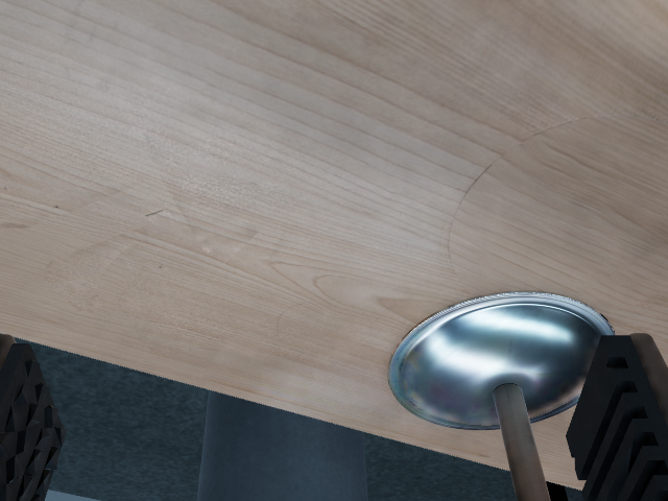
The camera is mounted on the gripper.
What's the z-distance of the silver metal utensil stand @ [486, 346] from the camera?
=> Approx. 44 cm
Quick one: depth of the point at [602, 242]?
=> Approx. 41 cm
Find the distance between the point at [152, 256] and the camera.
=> Approx. 40 cm
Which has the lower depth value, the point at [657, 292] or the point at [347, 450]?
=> The point at [657, 292]
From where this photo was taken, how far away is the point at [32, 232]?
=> Approx. 39 cm
